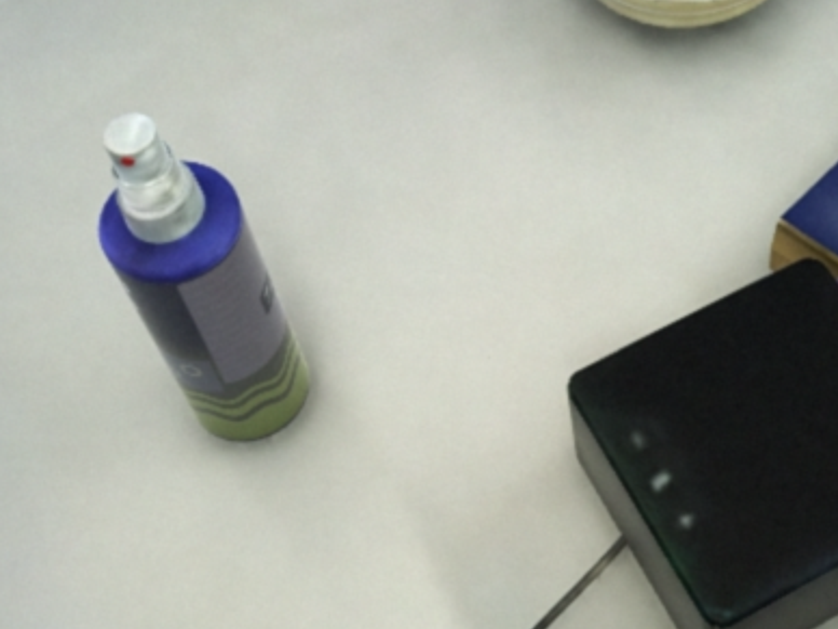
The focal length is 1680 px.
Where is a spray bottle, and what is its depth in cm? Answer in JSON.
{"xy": [242, 385], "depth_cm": 66.5}
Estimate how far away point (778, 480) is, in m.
0.619
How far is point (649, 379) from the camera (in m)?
0.643
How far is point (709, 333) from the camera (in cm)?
65.4
